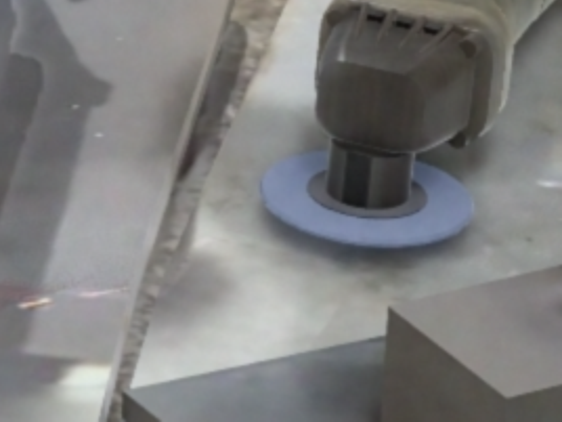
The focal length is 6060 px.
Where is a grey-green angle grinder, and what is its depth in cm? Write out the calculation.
Location: (393, 34)
Endpoints: (320, 21), (507, 95)
Span in pixels = √((507 - 320)² + (95 - 21)²) = 201 px
True span ≈ 9.0 cm
Distance = focal length × true span / span in pixels = 6060 × 9.0 / 201 = 271.3 cm
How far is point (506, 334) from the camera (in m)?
2.480
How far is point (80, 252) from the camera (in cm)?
266.0
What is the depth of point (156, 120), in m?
2.755
